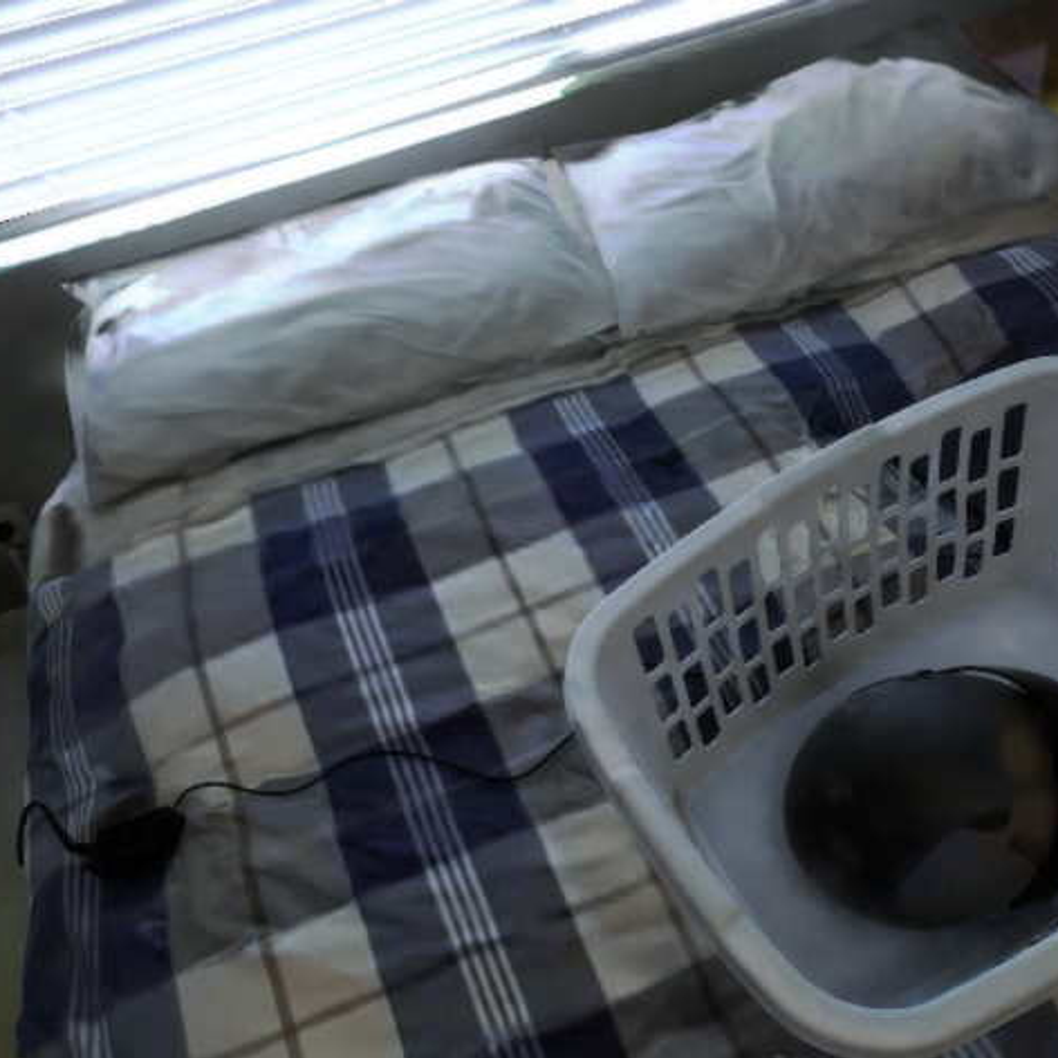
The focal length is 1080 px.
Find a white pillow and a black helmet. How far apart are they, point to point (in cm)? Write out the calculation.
White pillow: pixel (783, 216), depth ≈ 143.1 cm
Black helmet: pixel (924, 839), depth ≈ 83.3 cm
Gap across the image ≈ 66.4 cm
Depth gap = 143.1 - 83.3 = 59.8 cm
Total distance = sqrt(gap across the image^2 + depth gap^2) = sqrt(66.4^2 + 59.8^2) = 89.4 cm
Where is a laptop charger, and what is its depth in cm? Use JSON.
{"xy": [110, 846], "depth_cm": 98.3}
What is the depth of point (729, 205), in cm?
144.1
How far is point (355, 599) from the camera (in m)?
1.135
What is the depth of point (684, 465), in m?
1.230
